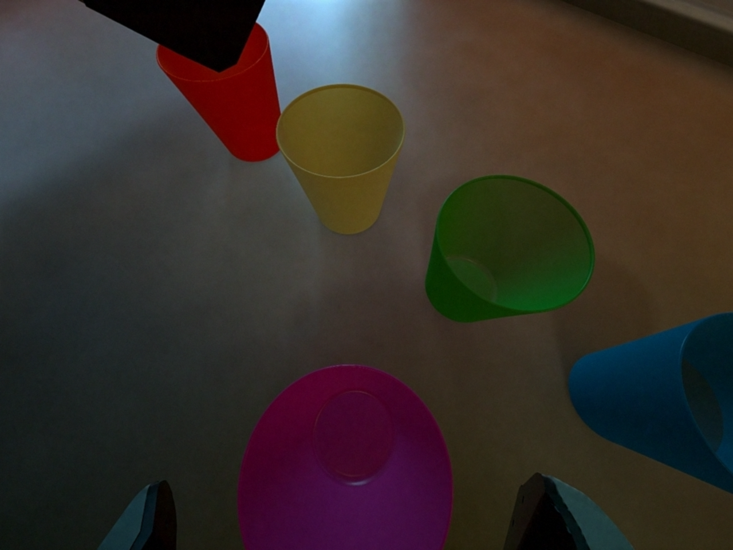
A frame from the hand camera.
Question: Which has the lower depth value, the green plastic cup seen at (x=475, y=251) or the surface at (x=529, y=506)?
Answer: the surface at (x=529, y=506)

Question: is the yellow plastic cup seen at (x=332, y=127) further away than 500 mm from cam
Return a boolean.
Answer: false

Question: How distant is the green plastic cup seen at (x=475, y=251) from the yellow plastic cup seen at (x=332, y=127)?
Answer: 14.6 cm

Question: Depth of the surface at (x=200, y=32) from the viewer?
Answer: 5.8 cm

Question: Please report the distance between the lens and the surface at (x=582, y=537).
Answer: 5.3 cm

